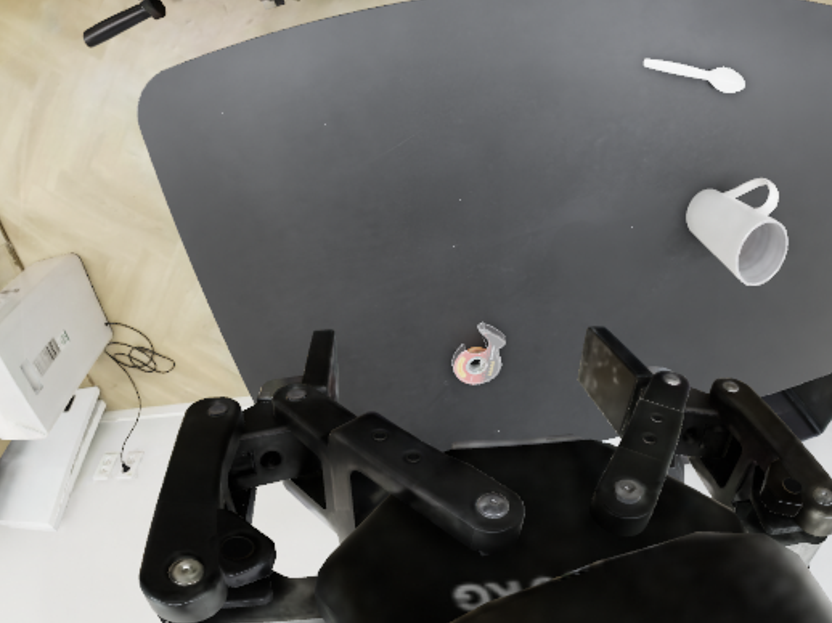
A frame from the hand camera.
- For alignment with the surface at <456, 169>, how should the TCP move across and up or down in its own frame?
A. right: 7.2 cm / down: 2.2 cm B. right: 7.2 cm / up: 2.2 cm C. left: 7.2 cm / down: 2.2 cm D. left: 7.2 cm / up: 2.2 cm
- B. right: 7.2 cm / up: 2.2 cm
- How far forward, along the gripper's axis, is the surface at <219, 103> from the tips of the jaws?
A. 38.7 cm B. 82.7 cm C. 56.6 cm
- A. 38.7 cm
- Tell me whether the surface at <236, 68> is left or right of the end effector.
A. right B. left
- B. left
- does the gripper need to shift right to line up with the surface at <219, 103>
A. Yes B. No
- B. No
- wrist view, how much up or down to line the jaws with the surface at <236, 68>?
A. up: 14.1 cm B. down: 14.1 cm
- A. up: 14.1 cm
